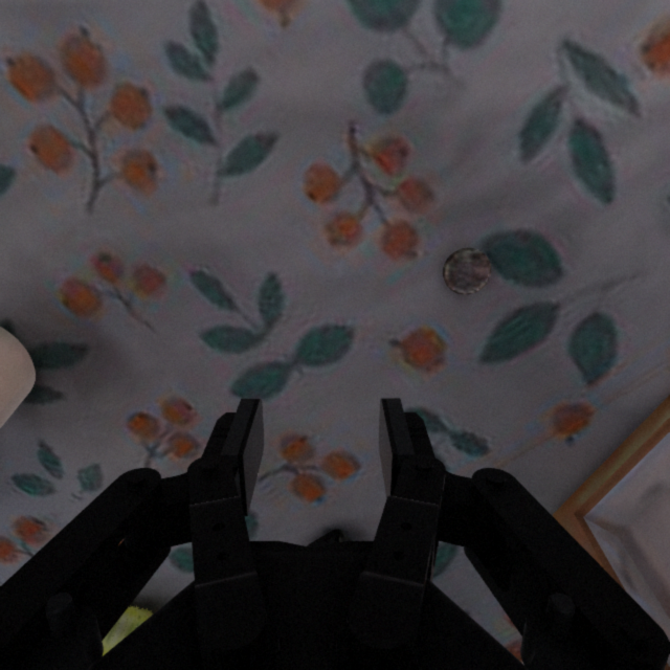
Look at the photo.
Who's farther from the camera here, point (275, 561) or point (326, 357)?
point (326, 357)

Straight-line distance, the coin @ (462, 274) to point (275, 561)?
20.0 centimetres

From the camera, how far is the coin @ (462, 274)?
28.4 centimetres

the depth at point (16, 36)?
24.9 centimetres

How far is point (566, 208) to point (16, 36)?
27.4 centimetres

camera to point (222, 659) longer than camera to point (566, 208)? Return a boolean.
false

Taking depth into account, what's the distance between point (37, 172) and point (222, 659)?
26.1 centimetres

